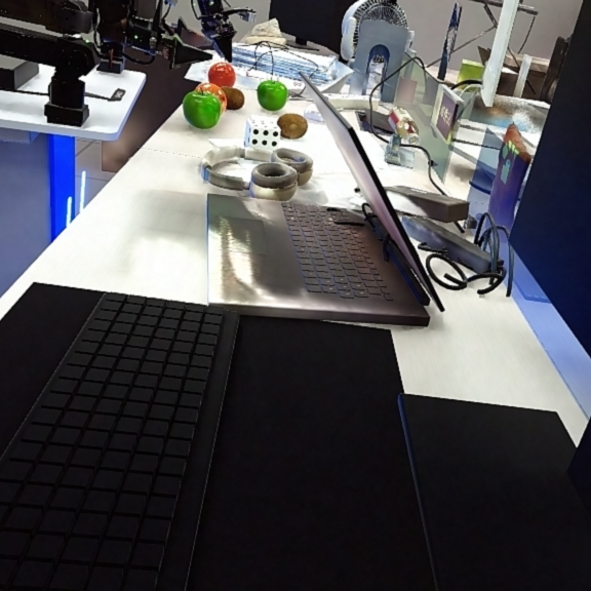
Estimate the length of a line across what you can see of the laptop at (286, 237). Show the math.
Physical span ≈ 22.9 cm
Edges: (207, 278), (383, 188)
Span in pixels = √((383 - 207)² + (278 - 188)²) = 198 px
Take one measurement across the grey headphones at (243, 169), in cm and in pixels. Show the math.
Physical span ≈ 19.1 cm
Edges: (201, 165), (310, 177)
Span in pixels = √((310 - 201)² + (177 - 165)²) = 110 px
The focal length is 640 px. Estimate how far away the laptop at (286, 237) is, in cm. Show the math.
Distance = focal length · physical span / span in pixels = 640 · 22.9 / 198 = 74.0 cm
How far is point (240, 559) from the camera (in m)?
0.419
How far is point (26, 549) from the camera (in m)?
0.377
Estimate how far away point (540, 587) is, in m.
0.432
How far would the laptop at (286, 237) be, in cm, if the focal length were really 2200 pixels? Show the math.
Distance = focal length · physical span / span in pixels = 2200 · 22.9 / 198 = 254.4 cm
